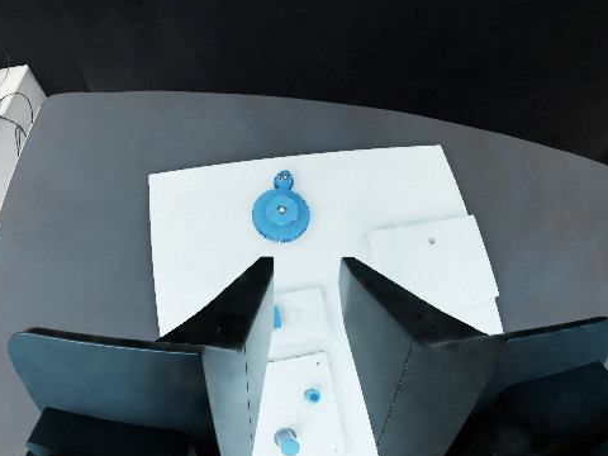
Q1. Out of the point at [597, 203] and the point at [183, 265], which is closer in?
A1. the point at [183, 265]

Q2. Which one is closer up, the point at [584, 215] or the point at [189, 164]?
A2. the point at [189, 164]

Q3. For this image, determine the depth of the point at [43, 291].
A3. 12 inches

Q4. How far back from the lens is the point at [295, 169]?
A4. 16 inches

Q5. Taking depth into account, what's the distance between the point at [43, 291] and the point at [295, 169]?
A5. 13 inches

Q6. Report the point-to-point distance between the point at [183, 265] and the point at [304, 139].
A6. 8 inches

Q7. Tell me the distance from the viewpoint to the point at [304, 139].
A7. 17 inches

